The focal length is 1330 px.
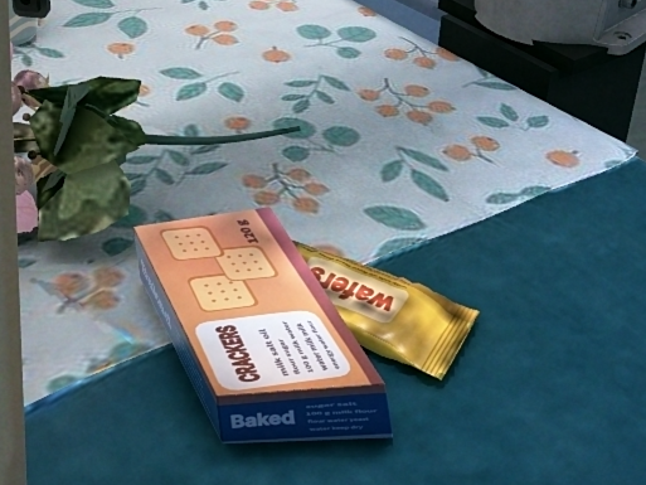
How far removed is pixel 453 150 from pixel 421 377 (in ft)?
0.931

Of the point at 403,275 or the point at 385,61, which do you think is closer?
the point at 403,275

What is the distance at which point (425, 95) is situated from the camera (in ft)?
3.705

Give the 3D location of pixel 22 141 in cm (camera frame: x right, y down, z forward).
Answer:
(-20.5, -6.9, 90.5)

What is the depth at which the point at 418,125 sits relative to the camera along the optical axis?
1.085 m

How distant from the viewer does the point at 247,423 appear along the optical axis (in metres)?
0.750

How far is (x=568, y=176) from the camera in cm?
103.1

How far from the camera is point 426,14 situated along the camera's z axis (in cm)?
142.9

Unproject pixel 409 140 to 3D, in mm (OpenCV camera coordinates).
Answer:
(69, -81, 1063)

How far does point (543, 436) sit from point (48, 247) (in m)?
0.358

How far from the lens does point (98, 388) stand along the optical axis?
79.3 cm

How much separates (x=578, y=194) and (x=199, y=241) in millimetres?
326

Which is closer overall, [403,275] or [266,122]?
[403,275]

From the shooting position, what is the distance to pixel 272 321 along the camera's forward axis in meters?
0.778

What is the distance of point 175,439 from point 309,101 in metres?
0.421

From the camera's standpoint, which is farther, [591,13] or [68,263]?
[591,13]

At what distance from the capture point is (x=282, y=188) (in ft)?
3.252

